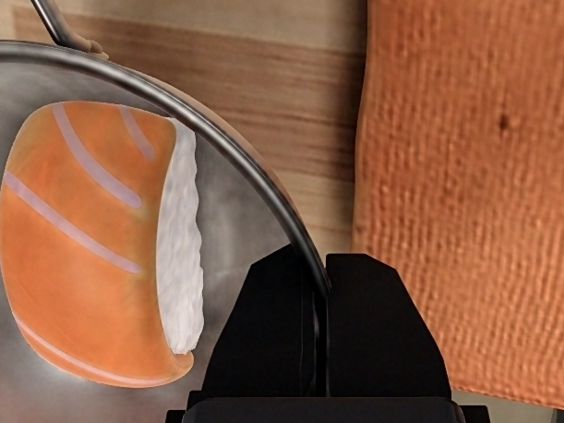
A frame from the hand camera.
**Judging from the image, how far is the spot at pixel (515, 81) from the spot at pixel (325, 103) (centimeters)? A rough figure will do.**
4 cm

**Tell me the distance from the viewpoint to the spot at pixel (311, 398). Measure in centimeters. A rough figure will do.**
10 cm

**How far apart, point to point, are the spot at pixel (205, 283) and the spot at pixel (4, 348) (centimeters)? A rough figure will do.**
4 cm

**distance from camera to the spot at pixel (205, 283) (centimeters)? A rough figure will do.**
20 cm

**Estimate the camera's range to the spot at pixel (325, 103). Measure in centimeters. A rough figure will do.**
21 cm

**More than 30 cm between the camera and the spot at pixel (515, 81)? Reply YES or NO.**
NO

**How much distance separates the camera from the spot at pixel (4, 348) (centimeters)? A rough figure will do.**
20 cm

